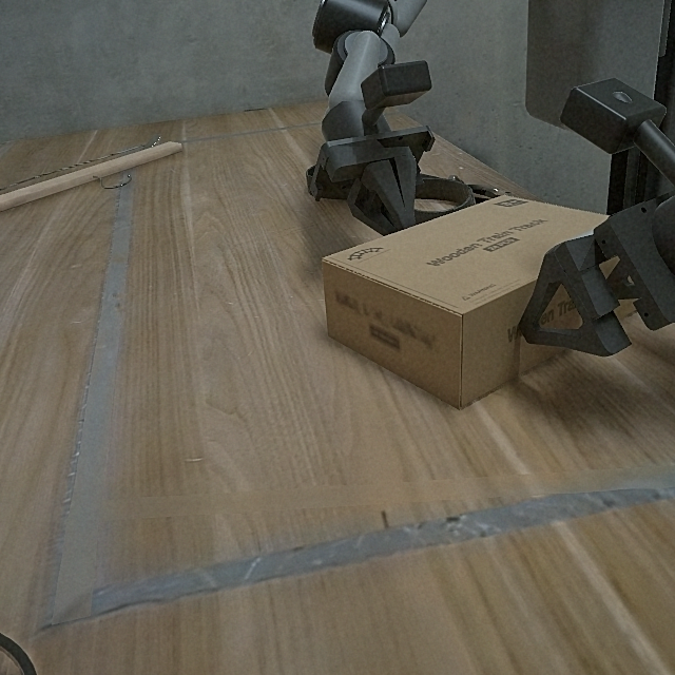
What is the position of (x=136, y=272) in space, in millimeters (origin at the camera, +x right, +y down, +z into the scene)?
(-201, -65, 726)

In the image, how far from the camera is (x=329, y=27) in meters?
0.680

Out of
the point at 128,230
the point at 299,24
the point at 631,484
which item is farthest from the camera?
the point at 299,24

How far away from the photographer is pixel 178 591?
1.143 feet

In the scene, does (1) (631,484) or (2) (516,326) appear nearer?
(1) (631,484)

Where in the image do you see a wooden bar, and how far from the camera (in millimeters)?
(112, 168), 1086 millimeters

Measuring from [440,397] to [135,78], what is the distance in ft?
3.856

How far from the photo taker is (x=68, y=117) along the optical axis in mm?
1418

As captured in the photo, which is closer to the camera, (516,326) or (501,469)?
(501,469)

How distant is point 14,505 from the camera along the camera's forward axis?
0.417 metres

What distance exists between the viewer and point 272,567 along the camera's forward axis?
356mm

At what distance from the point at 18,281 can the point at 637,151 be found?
2.488 ft

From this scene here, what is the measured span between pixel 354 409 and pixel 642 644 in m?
0.223

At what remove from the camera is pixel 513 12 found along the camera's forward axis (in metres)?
1.485

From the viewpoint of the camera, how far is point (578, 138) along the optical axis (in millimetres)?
1625

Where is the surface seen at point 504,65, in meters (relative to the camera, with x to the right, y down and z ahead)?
(0.351, -0.571, 1.528)

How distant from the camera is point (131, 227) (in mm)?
858

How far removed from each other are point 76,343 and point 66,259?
0.214 m
